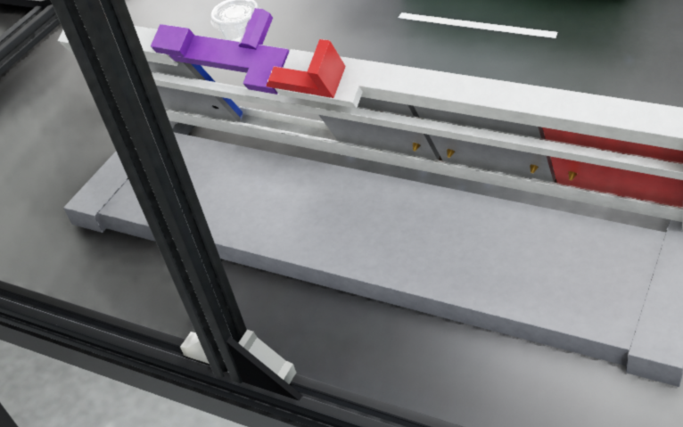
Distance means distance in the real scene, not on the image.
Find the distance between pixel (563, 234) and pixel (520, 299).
approximately 6.2 centimetres
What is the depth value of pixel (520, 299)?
approximately 53.7 centimetres
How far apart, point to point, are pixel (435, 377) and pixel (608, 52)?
approximately 35.2 centimetres
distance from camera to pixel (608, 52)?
approximately 73.6 centimetres
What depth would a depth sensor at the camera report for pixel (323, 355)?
approximately 55.4 centimetres
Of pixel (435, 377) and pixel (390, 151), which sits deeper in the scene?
pixel (390, 151)
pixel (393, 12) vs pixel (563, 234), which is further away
pixel (393, 12)
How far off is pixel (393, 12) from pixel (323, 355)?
approximately 39.4 centimetres
